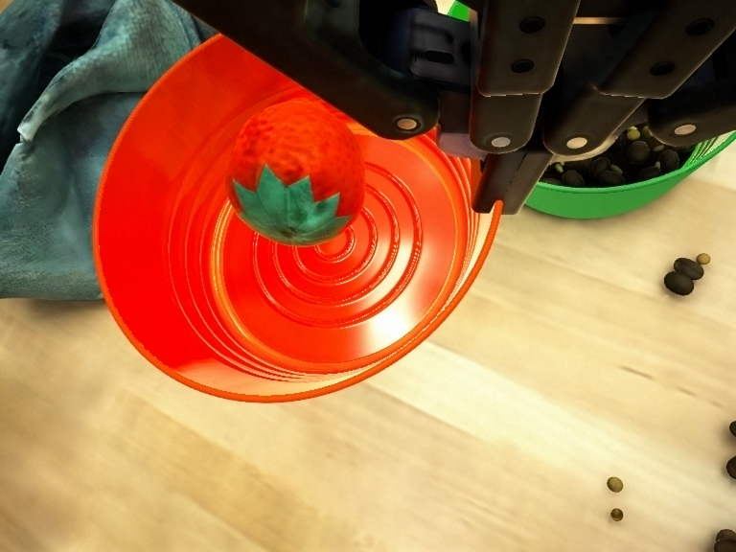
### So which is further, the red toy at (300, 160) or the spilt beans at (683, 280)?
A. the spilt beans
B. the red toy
A

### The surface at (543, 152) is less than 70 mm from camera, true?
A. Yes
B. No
B

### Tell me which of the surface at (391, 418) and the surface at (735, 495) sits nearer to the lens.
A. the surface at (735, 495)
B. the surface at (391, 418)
A

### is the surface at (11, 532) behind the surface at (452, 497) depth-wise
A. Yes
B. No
A

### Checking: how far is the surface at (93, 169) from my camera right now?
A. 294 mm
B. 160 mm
A

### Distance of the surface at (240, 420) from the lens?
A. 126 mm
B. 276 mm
B

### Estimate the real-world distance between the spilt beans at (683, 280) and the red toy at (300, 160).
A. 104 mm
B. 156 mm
B

